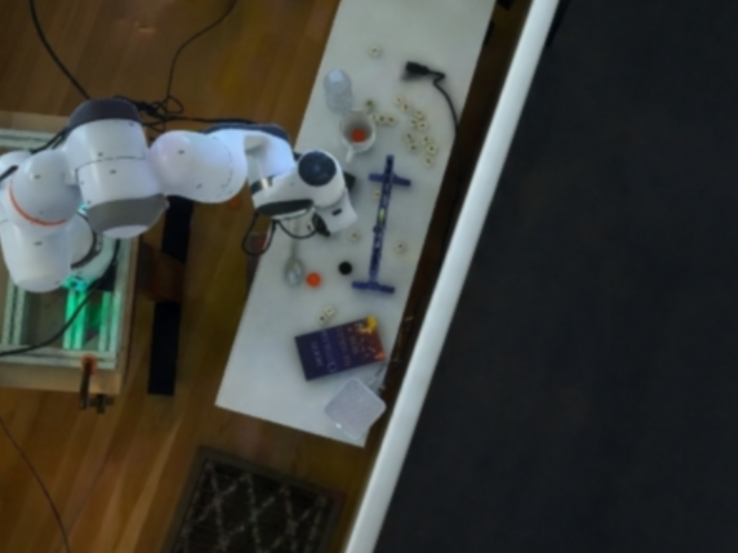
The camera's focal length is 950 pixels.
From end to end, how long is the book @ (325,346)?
0.19 metres

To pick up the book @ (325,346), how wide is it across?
0.11 metres

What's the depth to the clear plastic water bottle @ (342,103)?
2.19 metres

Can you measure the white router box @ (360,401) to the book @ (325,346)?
0.23 metres

